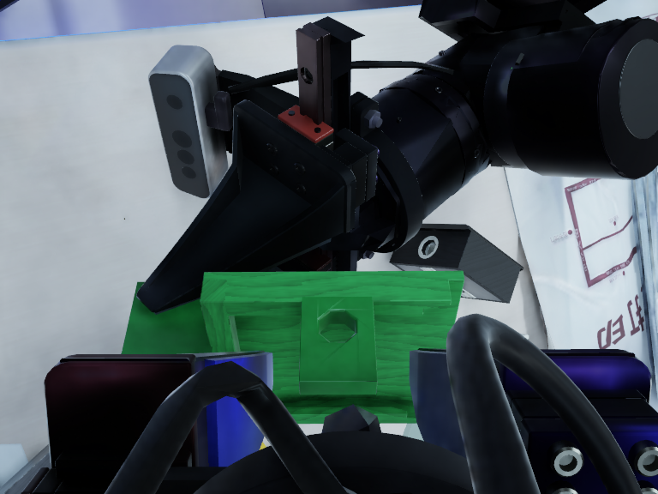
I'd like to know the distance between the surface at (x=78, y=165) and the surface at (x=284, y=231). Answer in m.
0.192 m.

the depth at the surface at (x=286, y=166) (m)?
0.262 m.

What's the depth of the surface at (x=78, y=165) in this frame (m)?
0.387 m.

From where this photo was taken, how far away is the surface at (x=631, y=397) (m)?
0.126 m.

